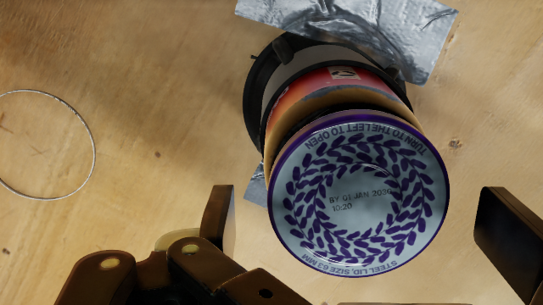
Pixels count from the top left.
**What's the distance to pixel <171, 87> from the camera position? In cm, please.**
29 centimetres

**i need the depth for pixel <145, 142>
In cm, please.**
30 centimetres

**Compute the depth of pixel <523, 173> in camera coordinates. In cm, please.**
30 centimetres

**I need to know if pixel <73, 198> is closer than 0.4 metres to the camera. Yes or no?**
yes

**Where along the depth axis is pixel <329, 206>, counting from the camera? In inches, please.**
6 inches

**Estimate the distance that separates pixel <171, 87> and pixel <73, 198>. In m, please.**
0.11 metres

